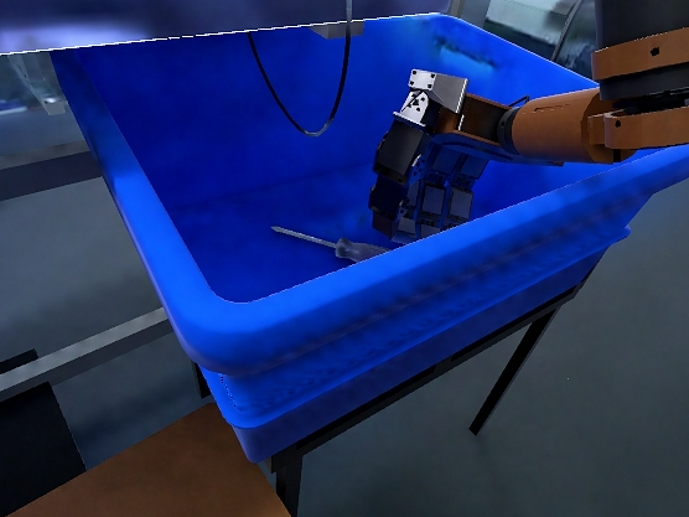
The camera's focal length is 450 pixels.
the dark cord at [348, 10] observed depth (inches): 13.5
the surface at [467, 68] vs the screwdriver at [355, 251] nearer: screwdriver at [355, 251]
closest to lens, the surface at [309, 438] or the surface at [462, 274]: surface at [462, 274]
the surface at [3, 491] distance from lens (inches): 25.2
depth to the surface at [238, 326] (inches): 8.1
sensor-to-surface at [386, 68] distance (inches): 25.3
